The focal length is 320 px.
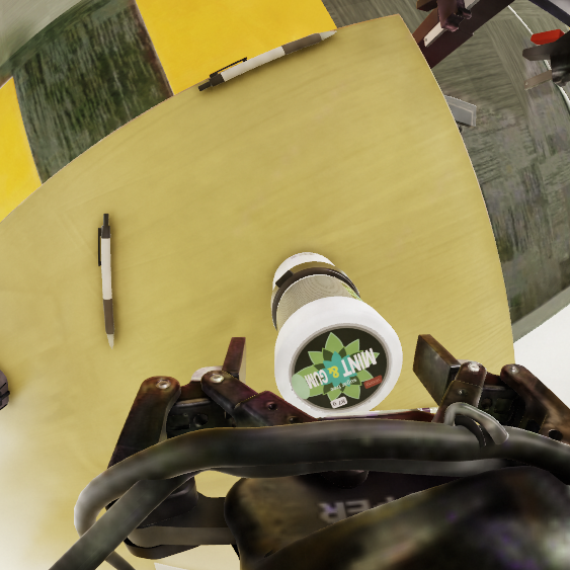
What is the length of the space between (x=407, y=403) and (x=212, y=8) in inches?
49.34

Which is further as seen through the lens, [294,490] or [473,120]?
[473,120]

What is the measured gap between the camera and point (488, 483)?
0.034 metres

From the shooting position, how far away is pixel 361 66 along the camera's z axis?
25.0 cm

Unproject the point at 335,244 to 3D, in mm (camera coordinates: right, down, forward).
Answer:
(46, -37, 293)

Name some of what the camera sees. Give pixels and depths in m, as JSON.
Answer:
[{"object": "pen", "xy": [108, 329], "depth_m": 0.296}]

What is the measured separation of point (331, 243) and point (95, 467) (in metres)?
0.440

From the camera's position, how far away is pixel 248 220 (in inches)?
11.20

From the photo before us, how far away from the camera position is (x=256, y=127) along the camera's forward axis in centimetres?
26.4

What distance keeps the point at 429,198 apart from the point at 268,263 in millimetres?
168

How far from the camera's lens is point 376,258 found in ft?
0.975

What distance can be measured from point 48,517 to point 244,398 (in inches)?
27.87

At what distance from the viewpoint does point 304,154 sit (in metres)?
0.271

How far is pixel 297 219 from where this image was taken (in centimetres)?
28.6

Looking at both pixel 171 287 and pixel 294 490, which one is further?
pixel 171 287

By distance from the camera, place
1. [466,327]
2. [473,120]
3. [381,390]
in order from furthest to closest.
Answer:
[473,120] > [466,327] > [381,390]

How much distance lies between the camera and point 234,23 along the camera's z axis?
2.739 ft

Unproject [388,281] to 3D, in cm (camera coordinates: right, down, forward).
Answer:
(10.0, -0.3, 30.3)
